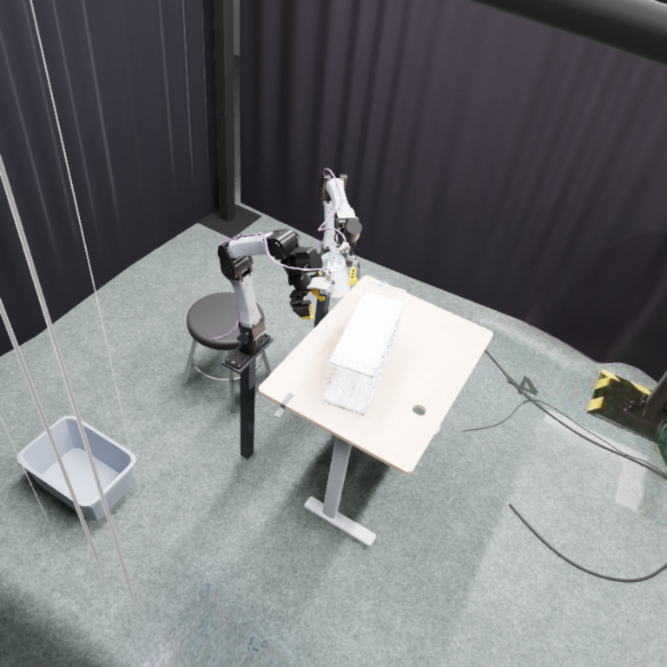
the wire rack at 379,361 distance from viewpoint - 2.0 meters
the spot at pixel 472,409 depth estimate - 3.0 meters
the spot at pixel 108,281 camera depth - 3.4 meters
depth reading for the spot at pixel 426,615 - 2.3 meters
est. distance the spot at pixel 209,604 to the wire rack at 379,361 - 1.1 meters
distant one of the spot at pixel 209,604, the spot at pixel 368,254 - The spot at pixel 368,254
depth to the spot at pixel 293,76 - 3.3 meters
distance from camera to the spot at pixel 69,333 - 3.1 meters
